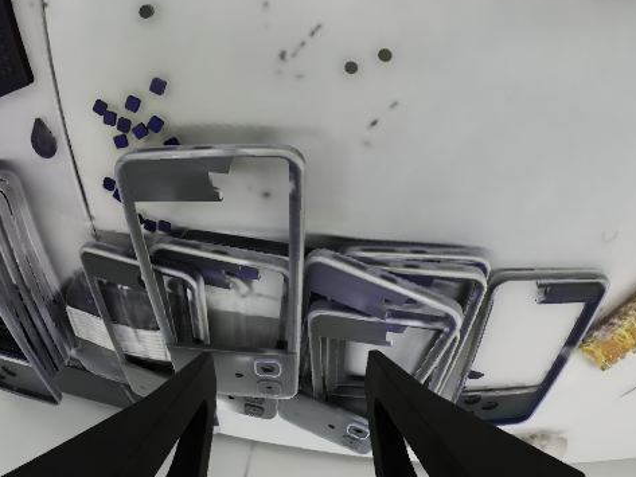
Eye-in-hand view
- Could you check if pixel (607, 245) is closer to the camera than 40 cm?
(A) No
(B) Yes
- B
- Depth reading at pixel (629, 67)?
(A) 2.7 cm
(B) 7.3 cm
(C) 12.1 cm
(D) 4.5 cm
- C
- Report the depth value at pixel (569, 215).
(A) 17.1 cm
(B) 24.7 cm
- A
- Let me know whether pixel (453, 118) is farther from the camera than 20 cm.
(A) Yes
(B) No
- B
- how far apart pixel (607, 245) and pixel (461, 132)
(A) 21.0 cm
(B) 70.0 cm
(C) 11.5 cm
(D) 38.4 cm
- C
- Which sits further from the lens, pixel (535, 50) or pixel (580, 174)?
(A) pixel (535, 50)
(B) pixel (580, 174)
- B
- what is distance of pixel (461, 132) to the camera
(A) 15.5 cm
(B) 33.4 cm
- A
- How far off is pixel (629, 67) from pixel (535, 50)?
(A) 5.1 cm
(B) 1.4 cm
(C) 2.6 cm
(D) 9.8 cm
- A
